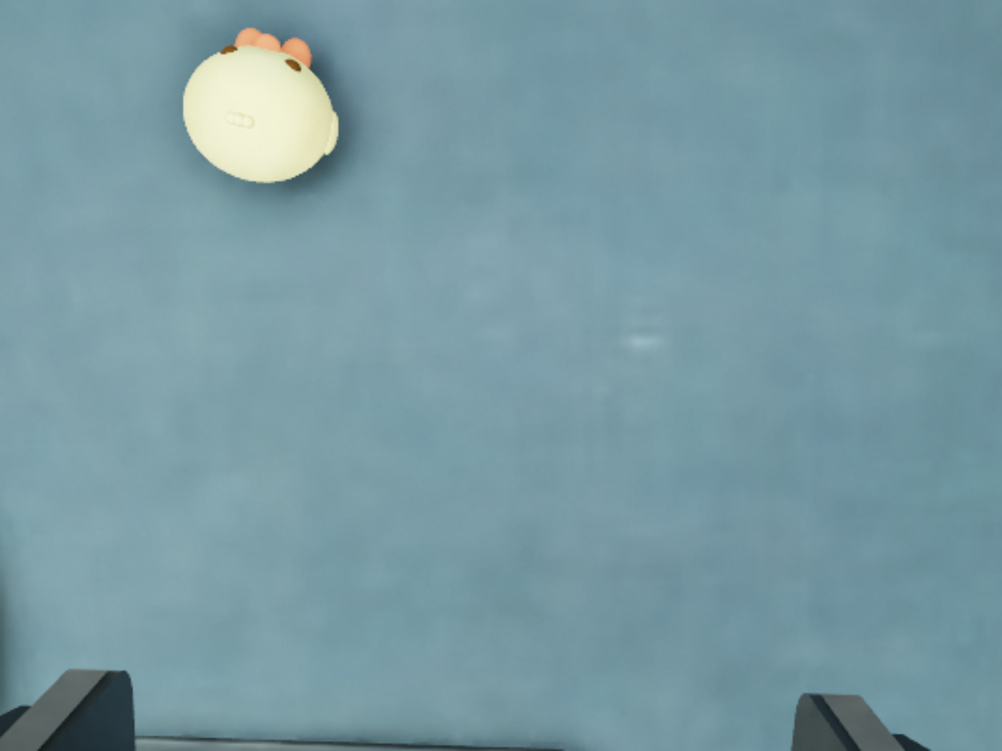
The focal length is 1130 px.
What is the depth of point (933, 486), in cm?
30.7
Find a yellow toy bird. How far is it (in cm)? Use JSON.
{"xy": [240, 127], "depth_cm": 25.1}
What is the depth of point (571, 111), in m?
0.283
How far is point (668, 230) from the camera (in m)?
0.291
